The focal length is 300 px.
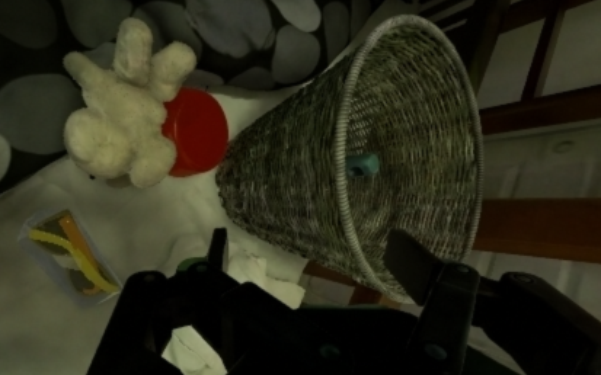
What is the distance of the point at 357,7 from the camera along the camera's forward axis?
22.26 inches

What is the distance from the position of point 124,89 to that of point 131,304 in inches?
11.05

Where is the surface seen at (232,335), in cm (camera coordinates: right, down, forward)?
(-2.3, 4.7, 8.8)

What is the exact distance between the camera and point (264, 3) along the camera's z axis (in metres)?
0.42

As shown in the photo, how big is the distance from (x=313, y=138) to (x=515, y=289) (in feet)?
0.60

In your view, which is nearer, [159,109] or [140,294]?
[140,294]

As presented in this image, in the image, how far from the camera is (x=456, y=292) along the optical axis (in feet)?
0.33

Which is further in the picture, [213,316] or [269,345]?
[213,316]

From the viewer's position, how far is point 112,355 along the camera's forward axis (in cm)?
6.4

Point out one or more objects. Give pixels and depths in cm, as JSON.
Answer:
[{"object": "wicker basket", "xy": [319, 141], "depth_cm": 26.0}, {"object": "cream plush toy", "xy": [112, 132], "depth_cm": 28.9}, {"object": "small clear plastic packet", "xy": [57, 230], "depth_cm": 25.7}]

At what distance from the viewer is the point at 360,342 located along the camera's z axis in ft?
0.28

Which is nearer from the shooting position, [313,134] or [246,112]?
[313,134]

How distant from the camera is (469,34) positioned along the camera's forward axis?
0.87m

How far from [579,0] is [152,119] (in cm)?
101.5

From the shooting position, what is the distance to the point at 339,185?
238 millimetres

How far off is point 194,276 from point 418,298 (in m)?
0.10

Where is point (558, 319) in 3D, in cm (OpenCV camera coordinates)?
(7.6, 4.1, 10.3)

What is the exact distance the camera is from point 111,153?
29.0cm
